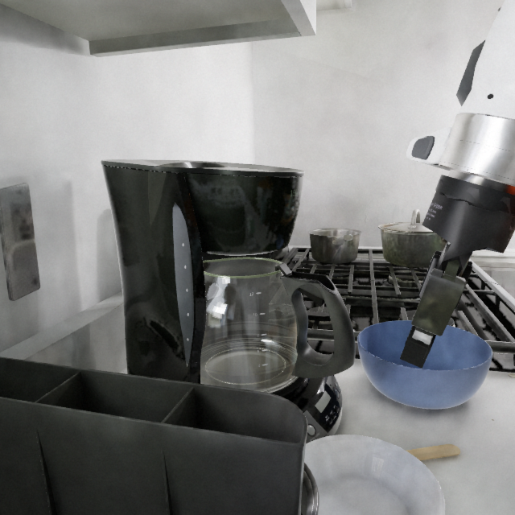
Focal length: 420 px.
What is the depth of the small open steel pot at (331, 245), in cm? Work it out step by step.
Physical size ~ 13.4 cm
Endpoints: (310, 245), (358, 245)
Size in the image = 358 - 310 = 48 px
Depth = focal length * physical size / size in the image = 420 * 13.4 / 48 = 117.2 cm
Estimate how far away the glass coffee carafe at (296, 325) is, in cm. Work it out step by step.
Physical size ~ 15.6 cm
Endpoints: (206, 323), (352, 327)
Size in the image = sqrt((352 - 206)**2 + (327 - 323)**2) = 146 px
Depth = focal length * physical size / size in the image = 420 * 15.6 / 146 = 44.9 cm
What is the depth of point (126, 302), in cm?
48.4
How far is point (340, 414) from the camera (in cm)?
50.5
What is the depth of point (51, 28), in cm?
54.0
